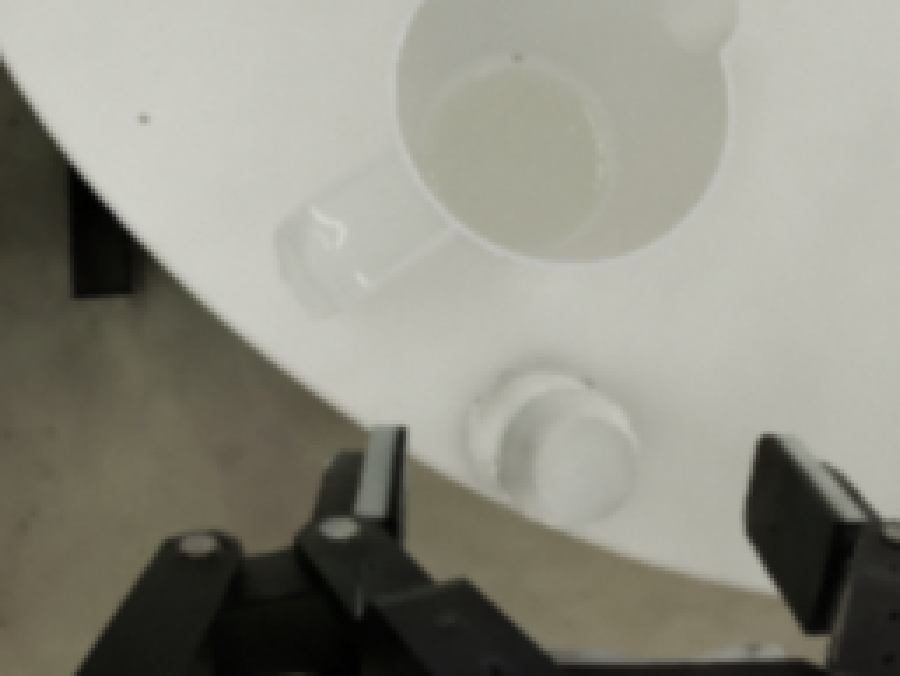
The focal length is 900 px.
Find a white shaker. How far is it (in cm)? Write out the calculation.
Pixel: (562, 439)
Edges: (504, 497), (605, 396)
Apparent size = sqrt((605 - 504)^2 + (497 - 396)^2) = 143 px
Actual size ≈ 3.8 cm
Distance from the camera = focal length * actual size / apparent size = 900 * 3.8 / 143 = 23.9 cm
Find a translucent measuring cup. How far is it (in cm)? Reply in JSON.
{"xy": [523, 110], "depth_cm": 28.2}
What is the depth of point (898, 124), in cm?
28.9
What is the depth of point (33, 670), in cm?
101.0
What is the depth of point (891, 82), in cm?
28.8
